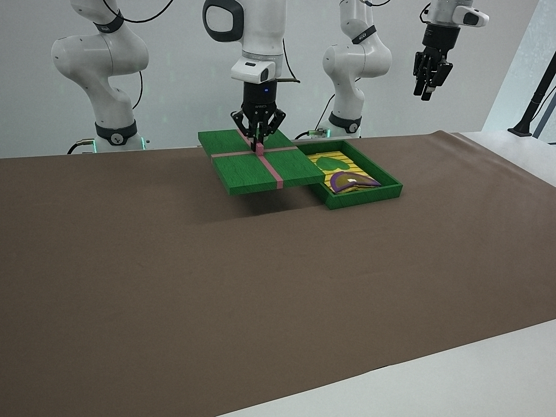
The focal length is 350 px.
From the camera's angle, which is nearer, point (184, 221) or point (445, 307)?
point (445, 307)

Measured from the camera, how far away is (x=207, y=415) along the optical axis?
17.54 inches

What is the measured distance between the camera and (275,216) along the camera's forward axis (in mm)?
819

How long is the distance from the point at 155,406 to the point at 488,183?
41.24 inches

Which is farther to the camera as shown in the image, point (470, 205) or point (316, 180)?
point (470, 205)

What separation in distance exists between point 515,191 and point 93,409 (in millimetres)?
1139

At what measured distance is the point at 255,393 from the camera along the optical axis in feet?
1.553

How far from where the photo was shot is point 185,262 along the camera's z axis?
67.3 centimetres

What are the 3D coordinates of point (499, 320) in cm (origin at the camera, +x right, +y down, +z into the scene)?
(38.8, 19.7, 61.0)

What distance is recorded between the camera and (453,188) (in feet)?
3.302

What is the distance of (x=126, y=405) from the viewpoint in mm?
450

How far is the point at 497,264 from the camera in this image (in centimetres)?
74.6

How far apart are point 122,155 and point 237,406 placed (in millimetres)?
787

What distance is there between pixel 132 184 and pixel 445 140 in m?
1.096

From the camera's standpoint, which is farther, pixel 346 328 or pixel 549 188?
pixel 549 188

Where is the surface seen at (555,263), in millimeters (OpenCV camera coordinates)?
(612, 120, 768)

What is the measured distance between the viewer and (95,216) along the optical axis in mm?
765
